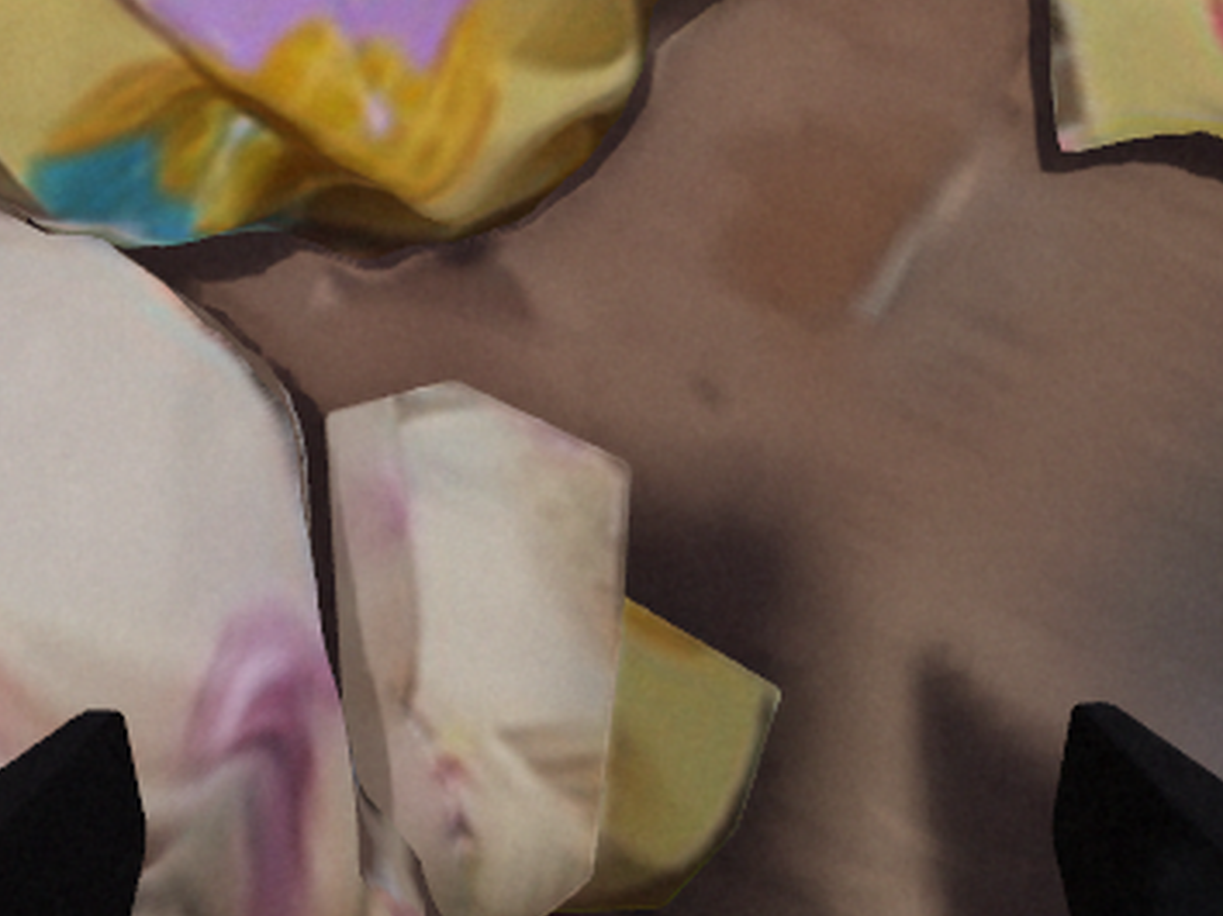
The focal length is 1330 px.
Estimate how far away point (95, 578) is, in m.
0.160
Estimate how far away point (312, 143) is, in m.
0.174
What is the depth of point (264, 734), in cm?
16.8
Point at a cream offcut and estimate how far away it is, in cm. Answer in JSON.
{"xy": [475, 551], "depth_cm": 20.0}
